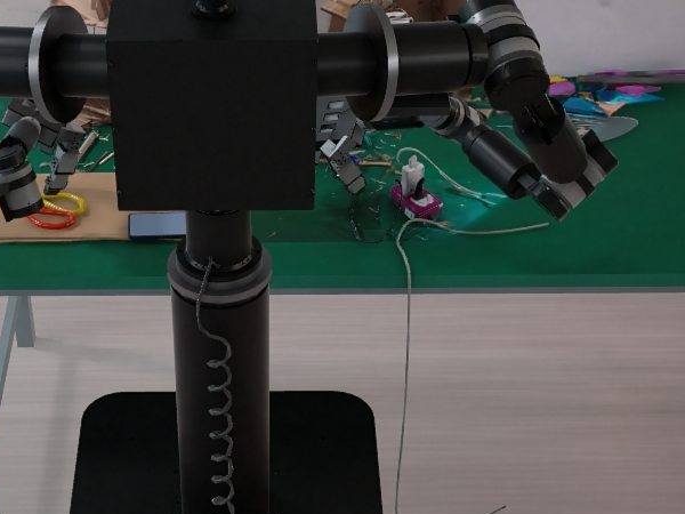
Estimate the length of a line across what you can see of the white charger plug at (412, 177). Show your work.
Actual span ≈ 7.4 cm
Opposite edges: (411, 193), (414, 155)
Span in the image = √((414 − 411)² + (193 − 155)²) = 38 px
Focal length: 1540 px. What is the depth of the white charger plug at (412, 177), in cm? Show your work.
Distance from the camera = focal length × actual span / span in the image = 1540 × 7.4 / 38 = 299.9 cm
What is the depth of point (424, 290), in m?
2.85
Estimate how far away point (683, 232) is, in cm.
286.3
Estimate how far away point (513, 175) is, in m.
2.52
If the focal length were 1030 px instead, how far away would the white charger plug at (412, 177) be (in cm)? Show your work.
Distance from the camera = focal length × actual span / span in the image = 1030 × 7.4 / 38 = 200.6 cm
